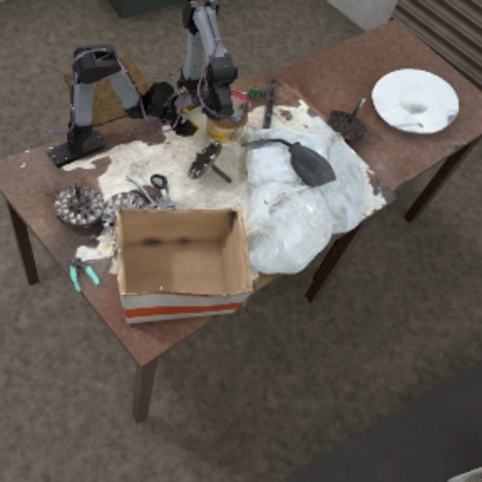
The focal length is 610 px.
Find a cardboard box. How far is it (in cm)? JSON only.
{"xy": [161, 243], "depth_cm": 196.2}
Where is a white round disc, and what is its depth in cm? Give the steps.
Position in the image: (397, 91)
Endpoints: (373, 101), (458, 101)
Span in pixels = 458 - 373 = 85 px
Actual span ≈ 32.5 cm
Depth = focal length · actual span / span in pixels = 610 · 32.5 / 85 = 233.2 cm
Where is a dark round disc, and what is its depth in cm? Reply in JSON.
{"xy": [358, 131], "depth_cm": 228.8}
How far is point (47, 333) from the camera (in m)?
2.664
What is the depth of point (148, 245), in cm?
195.4
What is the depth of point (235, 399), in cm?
259.1
